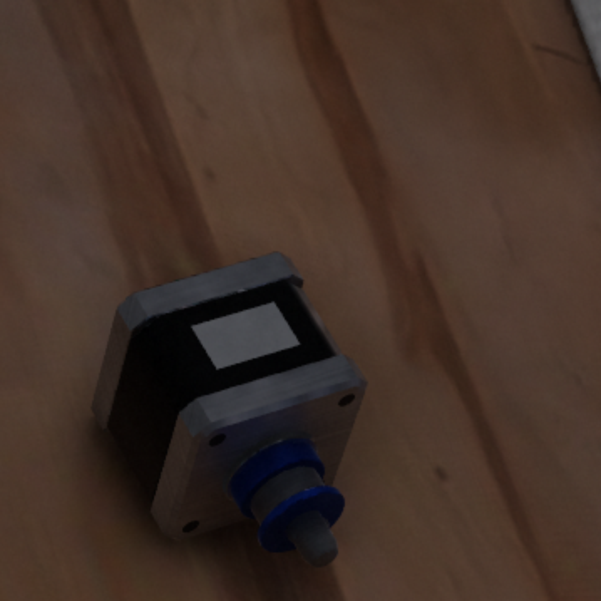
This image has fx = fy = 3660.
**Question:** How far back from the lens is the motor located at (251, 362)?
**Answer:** approx. 760 mm

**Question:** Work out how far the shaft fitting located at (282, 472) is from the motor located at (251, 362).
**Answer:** approx. 24 mm

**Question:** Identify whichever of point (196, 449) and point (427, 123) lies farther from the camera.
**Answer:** point (427, 123)

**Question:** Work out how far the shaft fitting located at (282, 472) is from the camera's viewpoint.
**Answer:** approx. 761 mm

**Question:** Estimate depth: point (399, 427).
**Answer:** approx. 812 mm

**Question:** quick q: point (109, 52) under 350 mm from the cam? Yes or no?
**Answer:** no

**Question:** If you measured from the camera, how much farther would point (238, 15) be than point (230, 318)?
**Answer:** approx. 115 mm

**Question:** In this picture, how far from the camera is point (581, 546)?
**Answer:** approx. 801 mm

